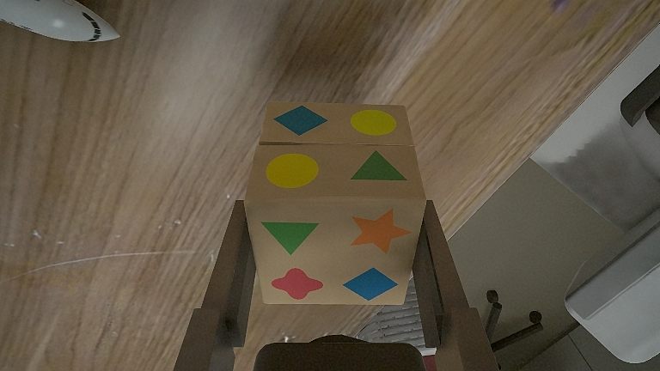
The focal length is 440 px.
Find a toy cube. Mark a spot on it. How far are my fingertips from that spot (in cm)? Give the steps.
Where the fingertips would meet: pixel (333, 218), depth ~ 14.6 cm
Toy cube: pixel (339, 209), depth ~ 11.9 cm
Ahead = object depth - fingertip depth = 11.9 - 14.6 = -2.7 cm
Right of the fingertips ~ 0.1 cm
Down from the fingertips ~ -0.5 cm
Straight-line distance = sqrt(ahead**2 + right**2 + down**2) = sqrt((-2.7)**2 + 0.1**2 + (-0.5)**2) = 2.7 cm
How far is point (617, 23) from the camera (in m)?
0.224
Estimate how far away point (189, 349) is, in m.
0.098
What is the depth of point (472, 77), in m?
0.228
